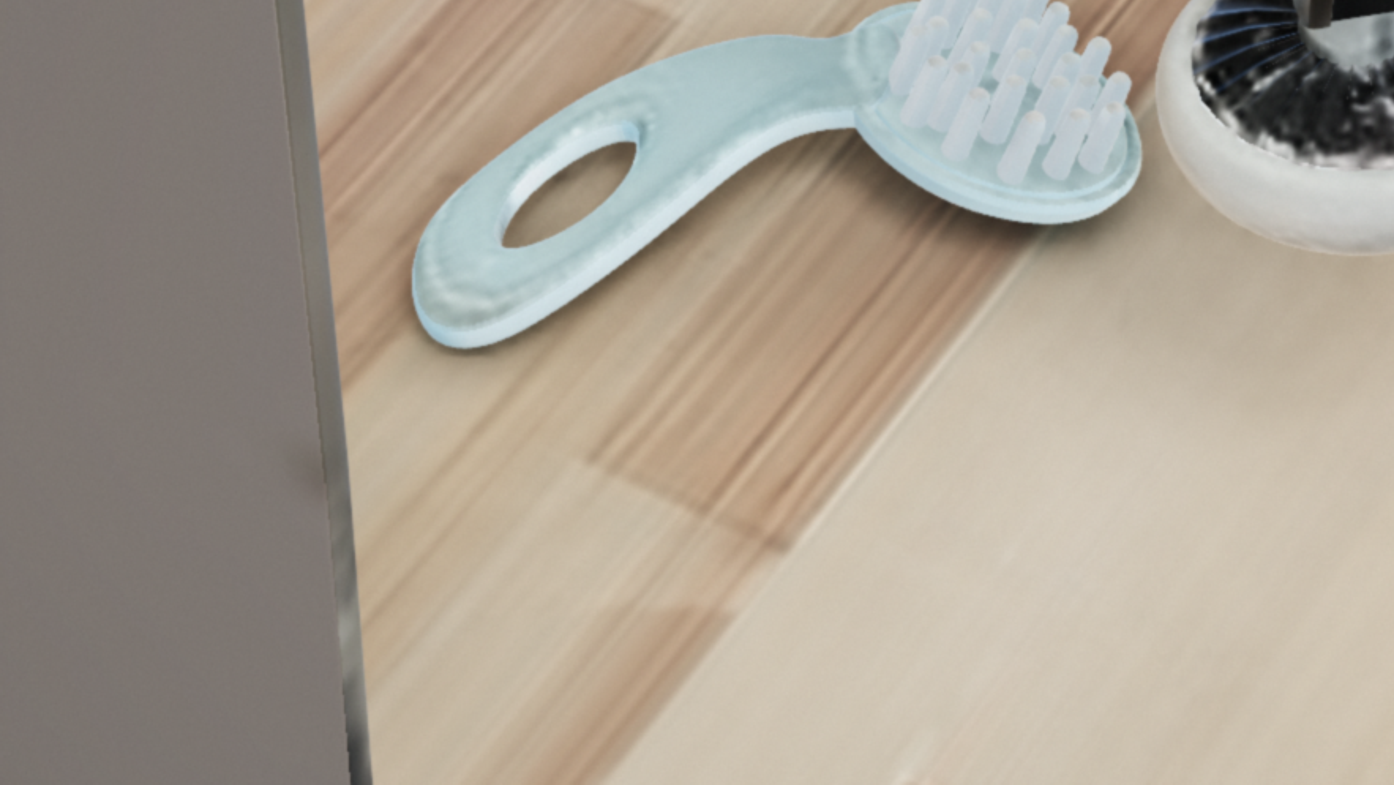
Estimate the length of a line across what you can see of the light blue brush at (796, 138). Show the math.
True size ≈ 9.2 cm
Endpoints: (434, 215), (1119, 71)
Size in pixels = √((1119 - 434)² + (215 - 71)²) = 700 px
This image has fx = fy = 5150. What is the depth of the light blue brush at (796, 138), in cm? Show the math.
Distance = focal length × true size / size in pixels = 5150 × 9.2 / 700 = 67.7 cm
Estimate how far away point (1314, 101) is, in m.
0.599
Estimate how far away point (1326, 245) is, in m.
0.599
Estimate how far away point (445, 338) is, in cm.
66.1
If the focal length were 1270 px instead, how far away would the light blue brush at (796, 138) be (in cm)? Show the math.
Distance = focal length × true size / size in pixels = 1270 × 9.2 / 700 = 16.7 cm
